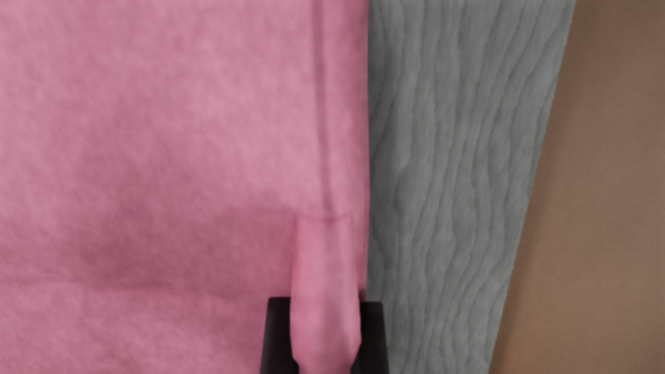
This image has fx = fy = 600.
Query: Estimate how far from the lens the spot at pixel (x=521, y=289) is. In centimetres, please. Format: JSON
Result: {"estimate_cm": 30.4}
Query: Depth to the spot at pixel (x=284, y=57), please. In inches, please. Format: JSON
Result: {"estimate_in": 3.8}
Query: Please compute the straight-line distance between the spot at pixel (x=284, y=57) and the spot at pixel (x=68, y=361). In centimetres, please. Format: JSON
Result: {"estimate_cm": 10.3}
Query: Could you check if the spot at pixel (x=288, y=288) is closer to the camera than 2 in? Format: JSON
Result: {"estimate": false}
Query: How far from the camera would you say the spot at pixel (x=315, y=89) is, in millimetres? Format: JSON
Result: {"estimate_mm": 98}
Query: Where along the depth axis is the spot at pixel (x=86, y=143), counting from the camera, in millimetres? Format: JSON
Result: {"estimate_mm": 109}
